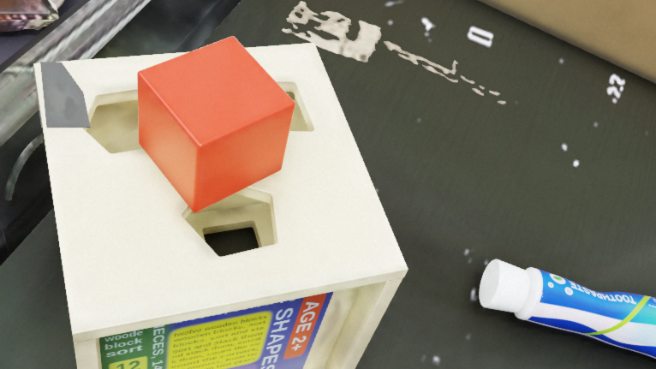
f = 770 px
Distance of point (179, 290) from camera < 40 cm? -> Yep.
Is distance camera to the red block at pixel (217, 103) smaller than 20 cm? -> Nope.
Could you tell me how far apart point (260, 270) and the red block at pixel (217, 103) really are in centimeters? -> 7.0 cm.
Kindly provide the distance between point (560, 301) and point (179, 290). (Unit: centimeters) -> 25.3 cm.
